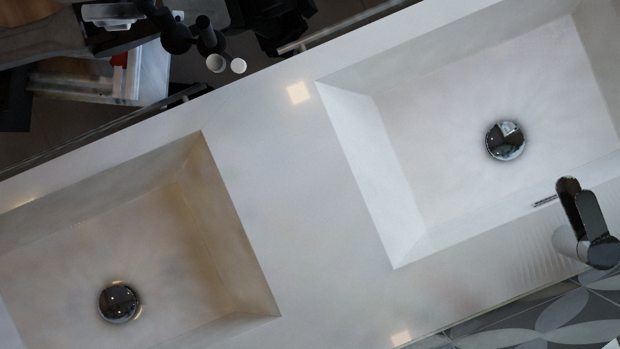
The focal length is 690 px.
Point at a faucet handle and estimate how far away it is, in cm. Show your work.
Pixel: (606, 251)
Opposite edges: (596, 198), (599, 270)
Span in the image = sqrt((599 - 596)^2 + (270 - 198)^2) = 72 px
Actual span: about 10.2 cm
Distance from the camera = focal length * actual span / span in the image = 690 * 10.2 / 72 = 97.7 cm
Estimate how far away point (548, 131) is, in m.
1.217
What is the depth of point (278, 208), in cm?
109.7
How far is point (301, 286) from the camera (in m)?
1.105
